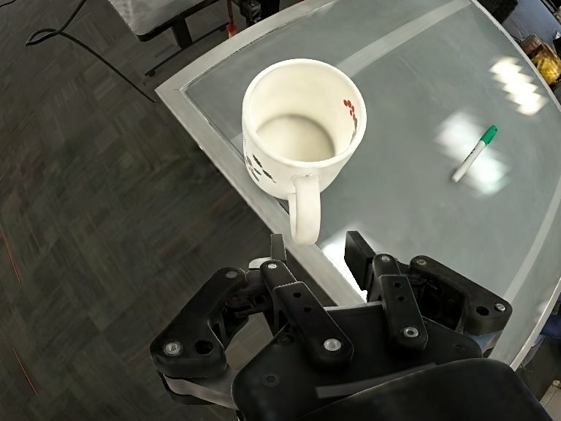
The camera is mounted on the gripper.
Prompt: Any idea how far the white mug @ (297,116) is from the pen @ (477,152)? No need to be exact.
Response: 24 centimeters

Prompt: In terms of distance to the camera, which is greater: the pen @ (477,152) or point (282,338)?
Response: the pen @ (477,152)

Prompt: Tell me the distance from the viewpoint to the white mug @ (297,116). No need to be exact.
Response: 28 centimeters

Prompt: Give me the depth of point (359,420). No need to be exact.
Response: 3 centimeters

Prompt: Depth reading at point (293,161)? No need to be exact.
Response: 17 centimeters

